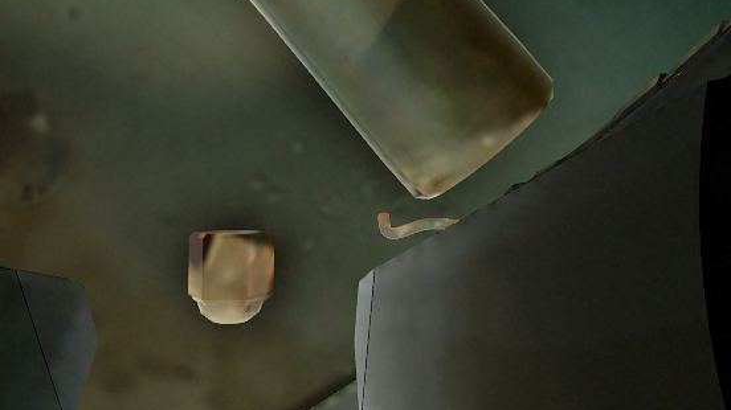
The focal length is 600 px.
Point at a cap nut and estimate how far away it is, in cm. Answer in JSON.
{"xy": [224, 287], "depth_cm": 13.0}
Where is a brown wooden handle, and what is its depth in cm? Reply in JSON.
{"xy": [454, 106], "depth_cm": 10.9}
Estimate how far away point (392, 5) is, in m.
0.108
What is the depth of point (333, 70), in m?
0.117
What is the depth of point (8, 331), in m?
0.061
